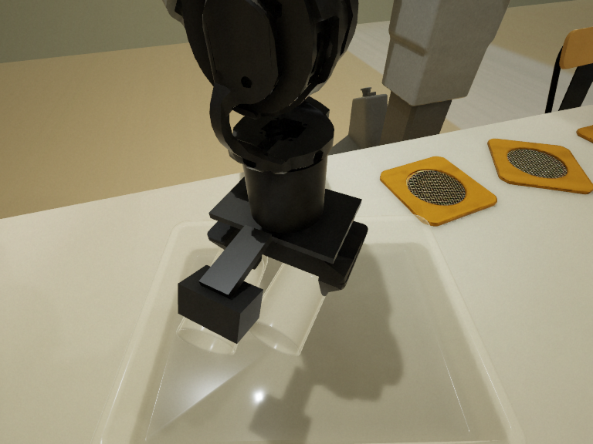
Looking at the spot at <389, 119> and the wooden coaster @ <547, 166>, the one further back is the spot at <389, 119>.
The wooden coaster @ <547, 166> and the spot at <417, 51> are thirty-six centimetres apart.
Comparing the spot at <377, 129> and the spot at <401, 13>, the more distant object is the spot at <377, 129>.
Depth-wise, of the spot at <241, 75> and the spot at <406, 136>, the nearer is the spot at <241, 75>.
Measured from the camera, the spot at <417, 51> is sixty-three centimetres away.
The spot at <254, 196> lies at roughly nineteen centimetres from the camera.
